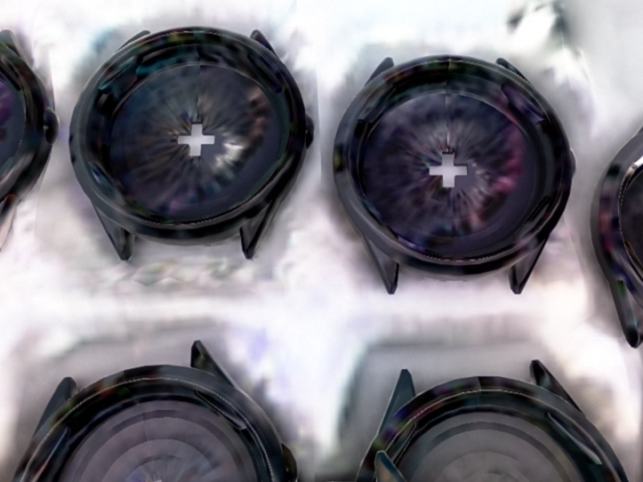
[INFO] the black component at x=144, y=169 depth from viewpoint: 12.3 centimetres.
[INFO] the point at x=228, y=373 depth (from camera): 11.0 centimetres.
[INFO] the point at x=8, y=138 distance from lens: 12.7 centimetres.
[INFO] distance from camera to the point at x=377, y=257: 10.9 centimetres.
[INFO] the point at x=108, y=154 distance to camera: 12.4 centimetres.
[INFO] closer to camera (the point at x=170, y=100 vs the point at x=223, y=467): The point at x=223, y=467.
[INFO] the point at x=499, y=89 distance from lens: 11.8 centimetres.
